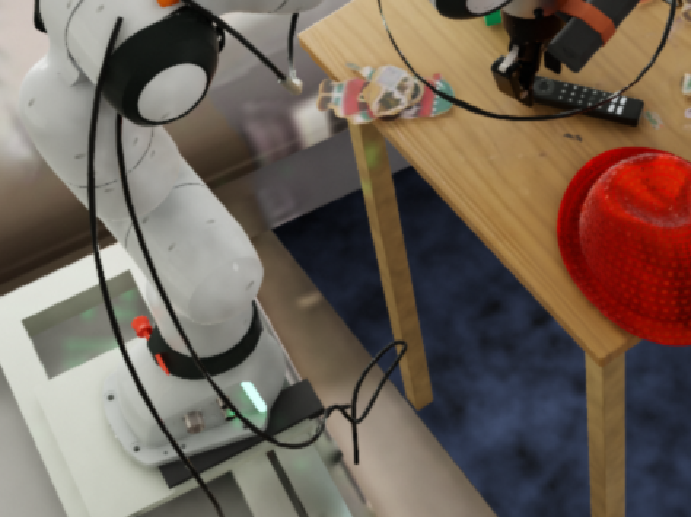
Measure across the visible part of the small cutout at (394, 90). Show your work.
True size ≈ 5.0 cm
Edges: (370, 89), (410, 92)
Apparent size = √((410 − 370)² + (92 − 89)²) = 40 px
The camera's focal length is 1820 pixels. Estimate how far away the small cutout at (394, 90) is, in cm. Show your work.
Depth = focal length × true size ÷ apparent size = 1820 × 5.0 ÷ 40 = 227.5 cm
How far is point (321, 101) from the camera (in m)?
2.211
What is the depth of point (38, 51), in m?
2.993
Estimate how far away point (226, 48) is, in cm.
295.9
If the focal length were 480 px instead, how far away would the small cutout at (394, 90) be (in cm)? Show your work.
Depth = focal length × true size ÷ apparent size = 480 × 5.0 ÷ 40 = 60.0 cm
